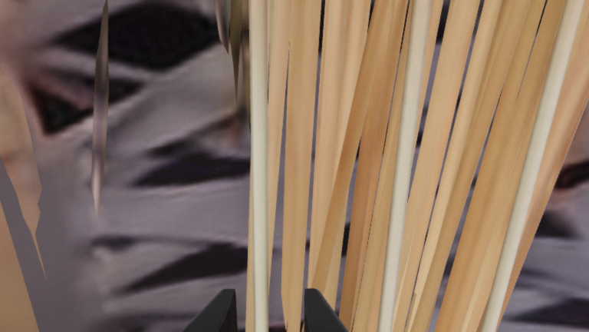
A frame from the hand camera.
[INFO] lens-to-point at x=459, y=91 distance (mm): 135
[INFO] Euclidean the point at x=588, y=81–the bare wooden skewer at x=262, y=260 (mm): 77
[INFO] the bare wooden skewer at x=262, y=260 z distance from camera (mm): 140
